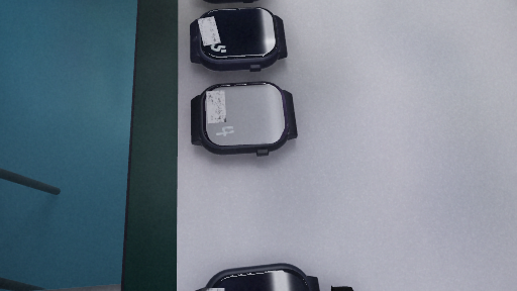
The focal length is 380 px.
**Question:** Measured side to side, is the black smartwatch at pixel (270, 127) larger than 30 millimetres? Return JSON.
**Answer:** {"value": true}

